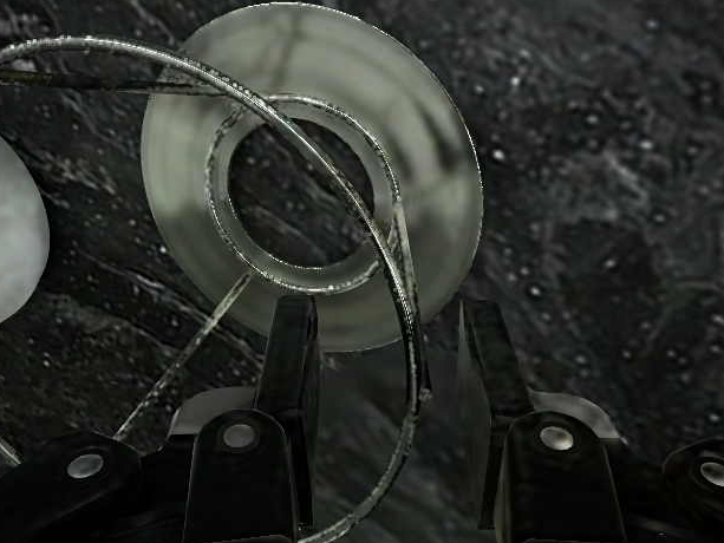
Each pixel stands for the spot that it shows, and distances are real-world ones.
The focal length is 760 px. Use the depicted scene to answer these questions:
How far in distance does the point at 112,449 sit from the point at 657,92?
0.136 meters

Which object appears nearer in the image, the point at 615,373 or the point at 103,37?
the point at 103,37

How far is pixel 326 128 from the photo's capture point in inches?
7.69

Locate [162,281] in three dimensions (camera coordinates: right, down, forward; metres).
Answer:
(-0.063, 0.003, 0.239)

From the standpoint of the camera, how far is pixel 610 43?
16.7cm

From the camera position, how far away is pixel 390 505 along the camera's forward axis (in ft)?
0.817

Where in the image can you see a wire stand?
[416, 237]

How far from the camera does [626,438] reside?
0.687ft

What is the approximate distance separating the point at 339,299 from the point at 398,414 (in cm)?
4.2

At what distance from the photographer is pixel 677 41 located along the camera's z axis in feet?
0.535

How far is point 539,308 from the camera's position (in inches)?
7.91

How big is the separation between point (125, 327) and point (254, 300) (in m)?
0.053

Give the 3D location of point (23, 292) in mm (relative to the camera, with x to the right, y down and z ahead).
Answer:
(-105, 6, 235)

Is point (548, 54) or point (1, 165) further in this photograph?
point (1, 165)

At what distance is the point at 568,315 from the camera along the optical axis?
0.653 ft

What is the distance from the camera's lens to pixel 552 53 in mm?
172

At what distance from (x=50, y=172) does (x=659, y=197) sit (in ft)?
0.575

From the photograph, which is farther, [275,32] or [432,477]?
[432,477]
